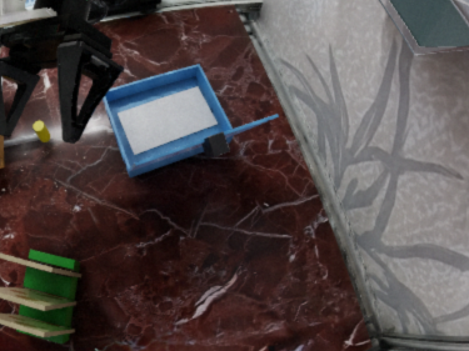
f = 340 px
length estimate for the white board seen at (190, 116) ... 13.9 cm
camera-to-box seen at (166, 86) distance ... 54.4 cm
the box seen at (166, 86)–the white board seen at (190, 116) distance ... 7.0 cm
